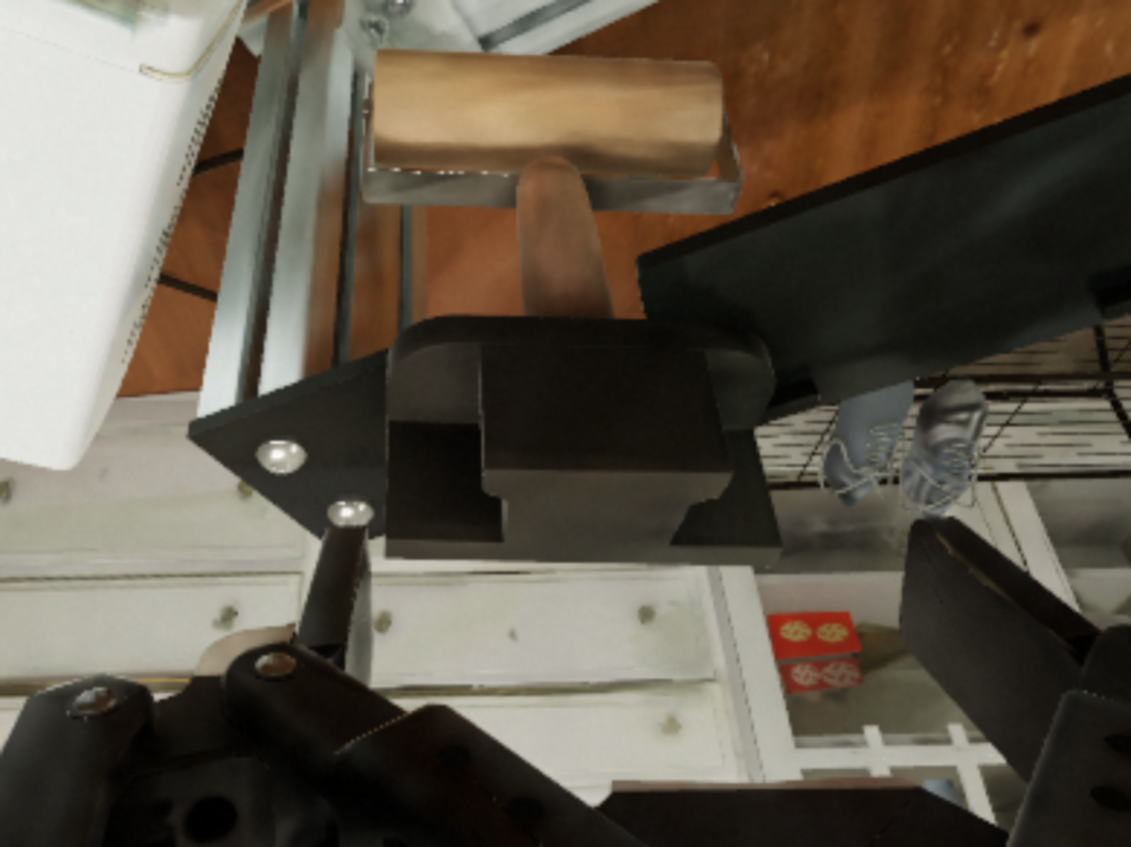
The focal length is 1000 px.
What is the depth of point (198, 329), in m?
0.648
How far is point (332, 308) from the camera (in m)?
0.313
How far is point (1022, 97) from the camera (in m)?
0.526
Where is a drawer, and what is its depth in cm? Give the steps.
Pixel: (630, 622)
Edges: (540, 574), (543, 684)
Size in pixels = √((543 - 540)² + (684 - 574)²) = 110 px
Actual size ≈ 18.7 cm
Distance from the camera = focal length · actual size / size in pixels = 1000 · 18.7 / 110 = 170.0 cm
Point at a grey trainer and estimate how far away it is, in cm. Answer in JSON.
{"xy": [848, 448], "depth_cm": 151.1}
